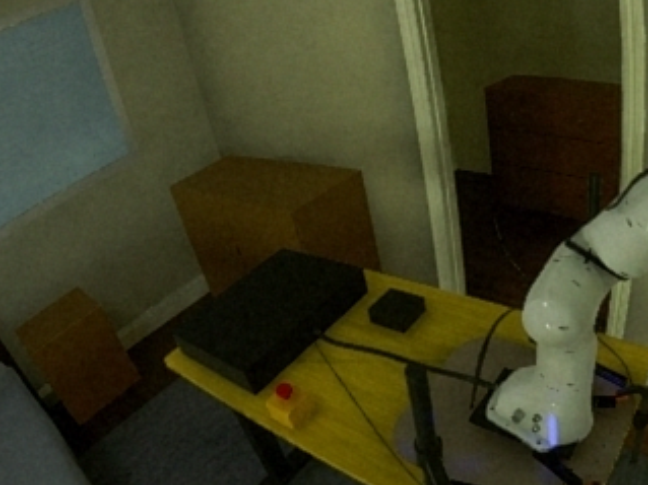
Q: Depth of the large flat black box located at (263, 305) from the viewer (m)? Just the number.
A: 1.43
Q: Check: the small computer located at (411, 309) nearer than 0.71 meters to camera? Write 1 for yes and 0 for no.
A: 0
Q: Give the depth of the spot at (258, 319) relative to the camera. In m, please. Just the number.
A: 1.38
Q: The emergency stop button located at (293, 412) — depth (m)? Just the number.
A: 1.10
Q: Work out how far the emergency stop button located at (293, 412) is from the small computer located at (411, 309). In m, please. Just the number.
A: 0.42
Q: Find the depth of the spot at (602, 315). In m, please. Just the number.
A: 2.29
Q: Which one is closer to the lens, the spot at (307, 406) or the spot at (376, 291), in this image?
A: spot at (307, 406)
